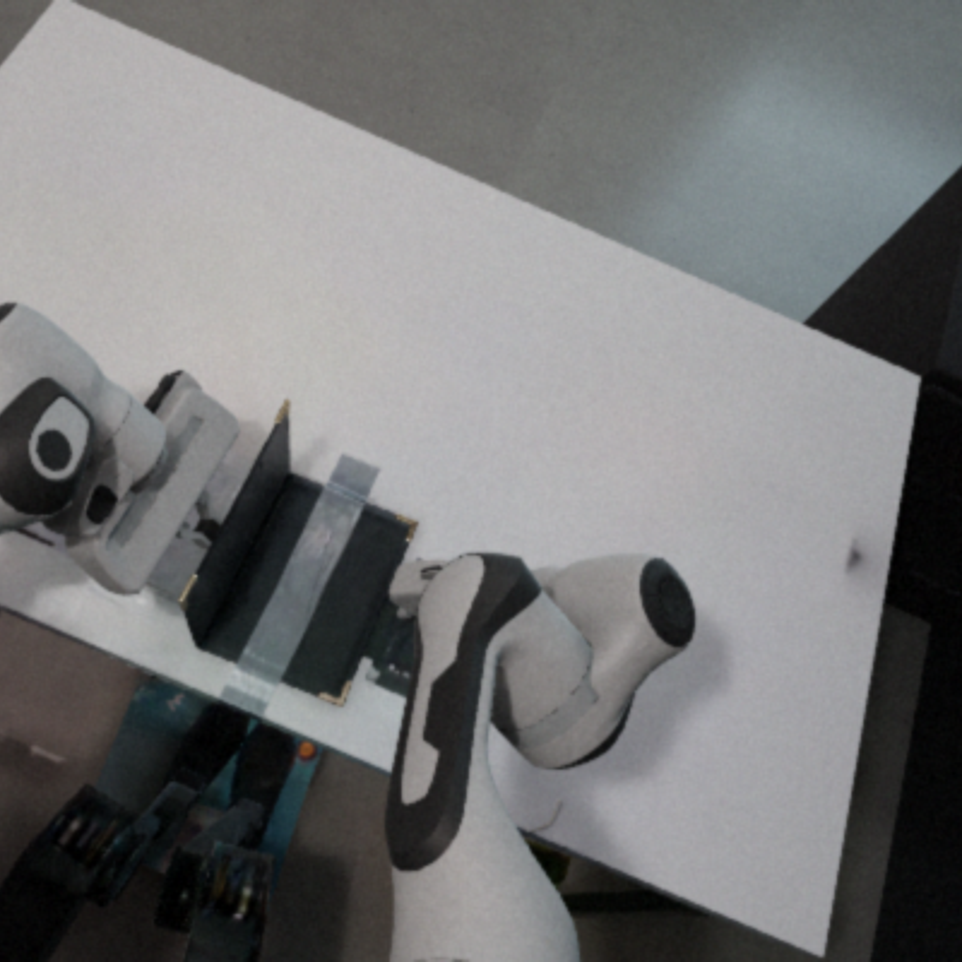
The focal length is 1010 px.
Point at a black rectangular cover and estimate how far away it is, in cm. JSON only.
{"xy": [369, 556], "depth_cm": 113.7}
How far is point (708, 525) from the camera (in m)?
1.243
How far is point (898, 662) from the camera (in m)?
2.062
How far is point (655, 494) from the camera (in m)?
1.246
